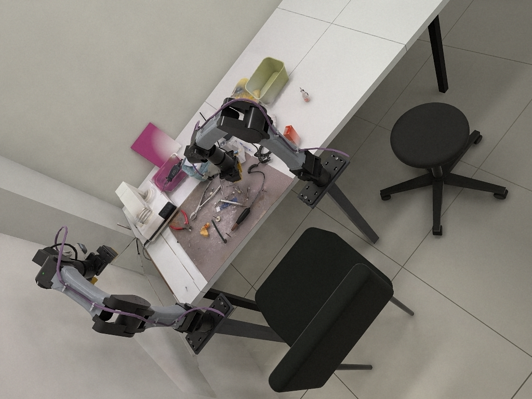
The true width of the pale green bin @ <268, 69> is 15 cm.
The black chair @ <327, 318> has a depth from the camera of 84 cm.
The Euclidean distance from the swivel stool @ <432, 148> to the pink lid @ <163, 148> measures 119 cm.
